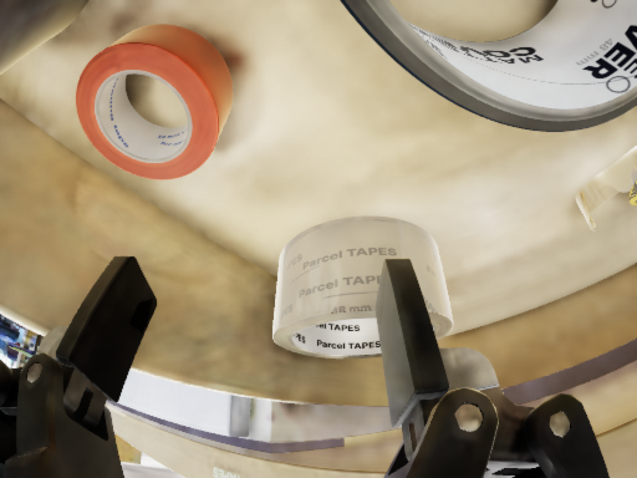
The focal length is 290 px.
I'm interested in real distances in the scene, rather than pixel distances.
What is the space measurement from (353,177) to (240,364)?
0.367ft

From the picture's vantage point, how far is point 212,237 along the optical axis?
6.25 inches

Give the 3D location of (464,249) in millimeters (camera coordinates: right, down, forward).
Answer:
(91, 7, 168)

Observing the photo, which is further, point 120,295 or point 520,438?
point 120,295

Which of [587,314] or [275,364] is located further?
[587,314]

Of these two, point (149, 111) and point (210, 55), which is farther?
point (149, 111)

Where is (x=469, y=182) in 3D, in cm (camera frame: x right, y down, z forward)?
(7.0, -2.6, 12.2)

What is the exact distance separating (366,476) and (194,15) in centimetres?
18.4

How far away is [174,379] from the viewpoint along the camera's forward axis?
11.1cm

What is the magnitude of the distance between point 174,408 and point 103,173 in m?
0.210

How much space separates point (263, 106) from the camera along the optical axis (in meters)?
0.094

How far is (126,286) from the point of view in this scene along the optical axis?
6.9 centimetres

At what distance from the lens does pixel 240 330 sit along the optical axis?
0.506 ft

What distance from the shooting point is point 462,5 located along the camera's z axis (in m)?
0.061

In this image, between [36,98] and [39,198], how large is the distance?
4.5cm

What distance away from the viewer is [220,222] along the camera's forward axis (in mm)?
148

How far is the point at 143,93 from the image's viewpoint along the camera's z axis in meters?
0.085
